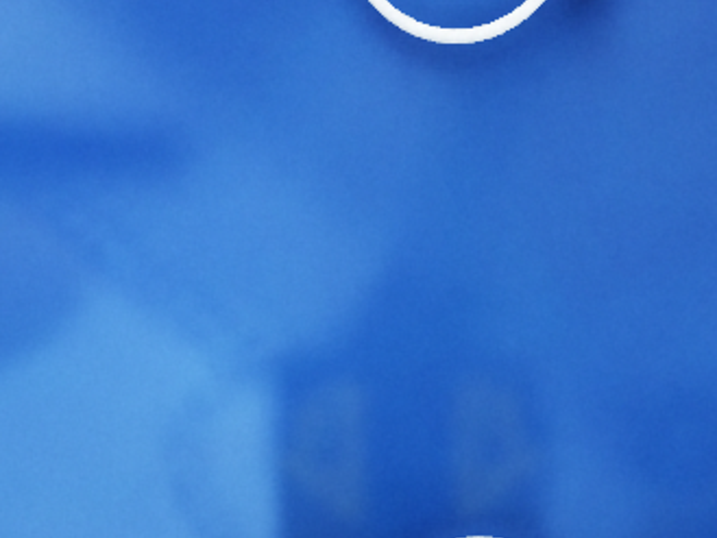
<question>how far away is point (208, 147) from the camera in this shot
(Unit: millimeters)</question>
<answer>Around 179 mm</answer>
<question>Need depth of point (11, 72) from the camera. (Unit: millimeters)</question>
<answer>Around 179 mm</answer>
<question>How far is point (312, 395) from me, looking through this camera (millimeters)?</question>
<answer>Around 185 mm</answer>
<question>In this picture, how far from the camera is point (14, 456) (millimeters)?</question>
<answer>Around 192 mm</answer>
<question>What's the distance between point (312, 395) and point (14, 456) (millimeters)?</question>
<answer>Around 69 mm</answer>
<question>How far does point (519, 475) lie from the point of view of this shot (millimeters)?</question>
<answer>Around 185 mm</answer>
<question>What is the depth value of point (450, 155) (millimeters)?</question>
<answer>Around 175 mm</answer>
